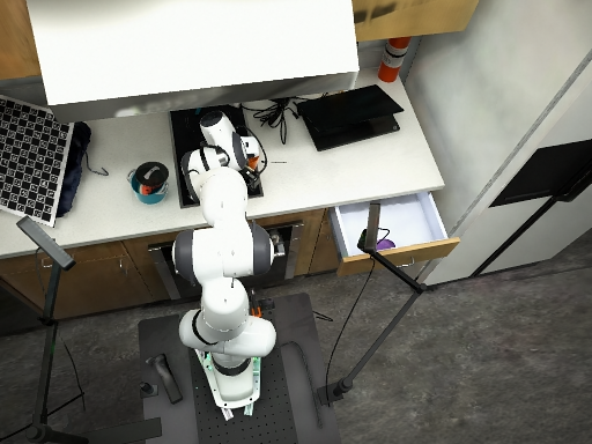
The z-distance from the camera to pixel (481, 134) is 1.71m.
In this photo, of the laptop @ (348, 116) and pixel (461, 316), the one closer to the camera is the laptop @ (348, 116).
Pixel (304, 34) has a depth from the camera of 1.23m.
For the dark blue cloth @ (75, 167) versus pixel (229, 268), closer to the camera is pixel (229, 268).
